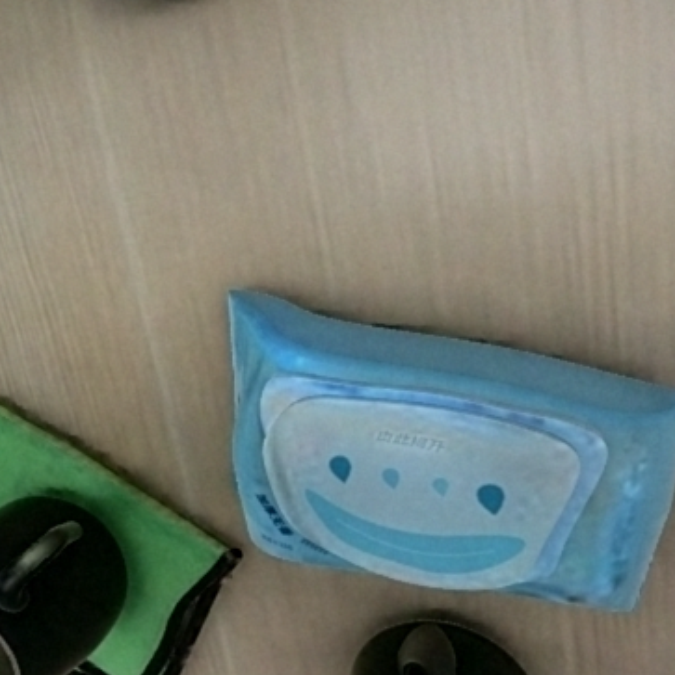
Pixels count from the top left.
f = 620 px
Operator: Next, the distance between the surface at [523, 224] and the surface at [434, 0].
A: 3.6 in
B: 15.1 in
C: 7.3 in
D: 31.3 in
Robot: A
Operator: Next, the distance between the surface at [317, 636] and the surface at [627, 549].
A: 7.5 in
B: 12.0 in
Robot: A
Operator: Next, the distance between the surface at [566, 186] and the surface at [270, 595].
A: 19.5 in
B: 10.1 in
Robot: B
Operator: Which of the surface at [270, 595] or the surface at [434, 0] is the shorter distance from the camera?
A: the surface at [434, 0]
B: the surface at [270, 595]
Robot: A
